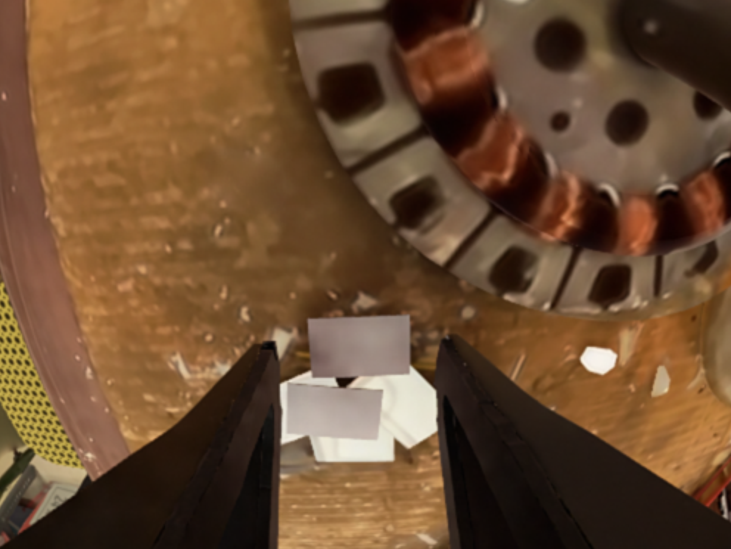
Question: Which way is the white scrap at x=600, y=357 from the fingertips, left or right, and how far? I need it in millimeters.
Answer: right by 72 millimeters

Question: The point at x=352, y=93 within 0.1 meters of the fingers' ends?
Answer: yep

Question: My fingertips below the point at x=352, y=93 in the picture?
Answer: yep

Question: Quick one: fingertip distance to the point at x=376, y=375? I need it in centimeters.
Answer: 1.3 centimeters

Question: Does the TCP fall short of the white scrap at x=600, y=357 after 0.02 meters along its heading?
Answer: nope

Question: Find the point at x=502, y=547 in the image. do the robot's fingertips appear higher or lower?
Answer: higher

